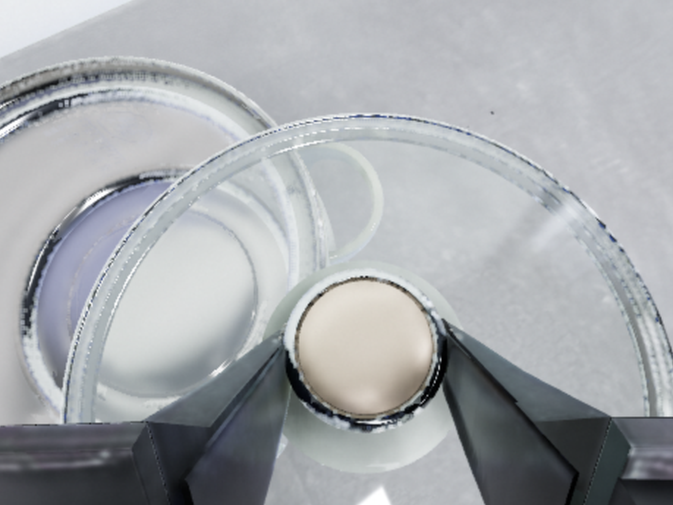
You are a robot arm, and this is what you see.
### camera to the point at (276, 33) distance pls
No need to be exact.
~43 cm

### Report the depth value at the point at (469, 18). No need to be exact.
~42 cm

### depth of the point at (484, 47)
No need to be exact.
~41 cm

### what is distance of the point at (185, 420) to the camera
No need to be exact.
~8 cm

### distance camera the point at (371, 400)
No need to be exact.
~11 cm

### Could you check which is nearer to the camera, the point at (399, 347) or the point at (510, 483)?
the point at (510, 483)

